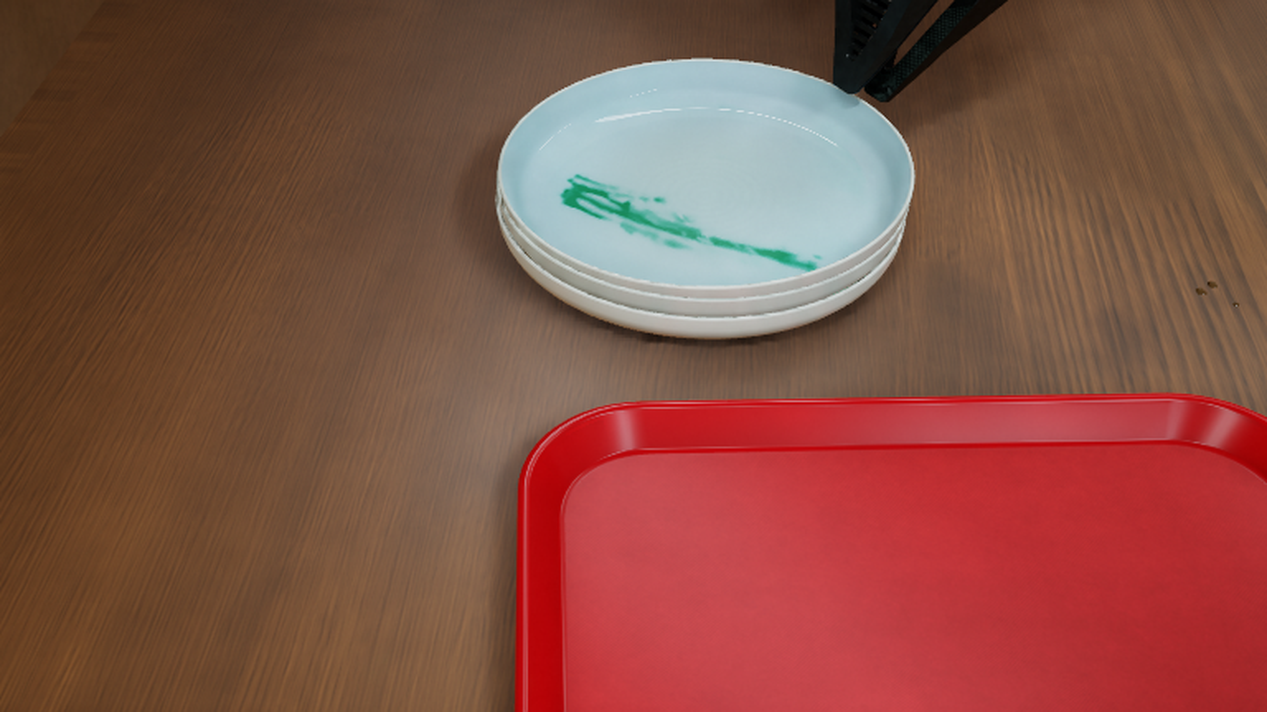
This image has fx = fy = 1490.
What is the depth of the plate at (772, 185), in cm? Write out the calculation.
Real size ~ 18.6 cm
Edge pixels: (498, 178), (913, 178)
Apparent size = 913 - 498 = 415 px
Depth = focal length * real size / apparent size = 1490 * 18.6 / 415 = 66.8 cm
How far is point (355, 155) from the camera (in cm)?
73.8
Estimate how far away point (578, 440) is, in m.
0.56
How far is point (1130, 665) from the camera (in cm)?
49.6
